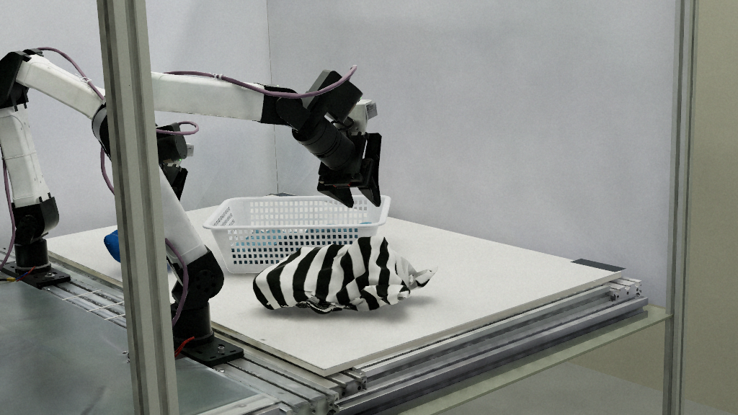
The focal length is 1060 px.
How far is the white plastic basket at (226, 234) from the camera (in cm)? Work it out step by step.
True size ≈ 31.4 cm
Opposite edges: (213, 235), (376, 232)
Apparent size = √((376 − 213)² + (235 − 232)²) = 163 px
Distance from the camera = focal length × true size ÷ apparent size = 1060 × 31.4 ÷ 163 = 204.2 cm
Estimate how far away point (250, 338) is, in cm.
170.6
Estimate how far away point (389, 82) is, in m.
2.479
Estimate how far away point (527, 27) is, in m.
2.130
